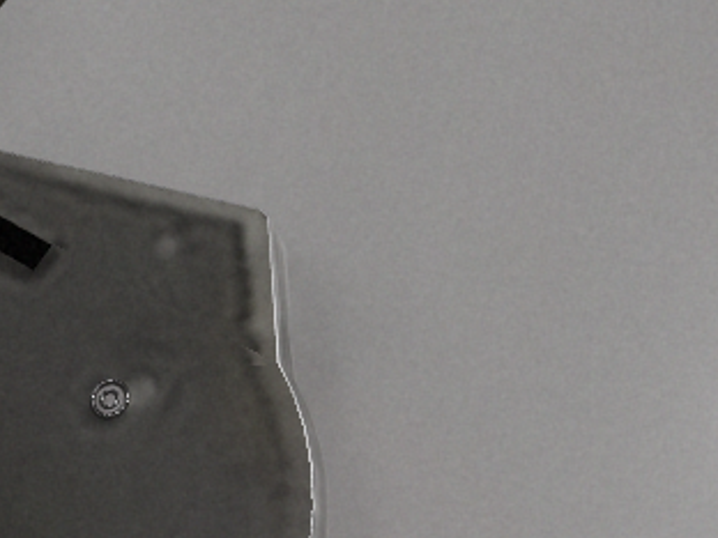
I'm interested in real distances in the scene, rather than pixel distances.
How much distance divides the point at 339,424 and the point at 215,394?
3.6 centimetres

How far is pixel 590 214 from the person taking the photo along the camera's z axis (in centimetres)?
25.9

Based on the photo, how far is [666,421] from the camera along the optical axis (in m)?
0.23

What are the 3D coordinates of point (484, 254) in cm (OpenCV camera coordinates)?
(3.6, -0.4, 25.9)

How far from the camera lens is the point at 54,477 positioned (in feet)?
0.75

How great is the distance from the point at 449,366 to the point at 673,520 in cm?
6.9

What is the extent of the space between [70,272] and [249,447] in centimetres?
7.4

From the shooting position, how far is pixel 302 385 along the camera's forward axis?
0.822 feet

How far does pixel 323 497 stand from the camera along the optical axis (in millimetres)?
227

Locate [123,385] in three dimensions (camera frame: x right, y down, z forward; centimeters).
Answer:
(-6.2, 3.1, 23.5)

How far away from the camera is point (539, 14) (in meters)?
0.29

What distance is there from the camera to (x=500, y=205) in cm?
26.4

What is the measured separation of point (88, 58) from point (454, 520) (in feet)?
0.64

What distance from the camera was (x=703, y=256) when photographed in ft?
0.82

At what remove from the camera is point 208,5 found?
30.9cm

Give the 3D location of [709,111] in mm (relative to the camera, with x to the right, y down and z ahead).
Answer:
(105, -47, 266)
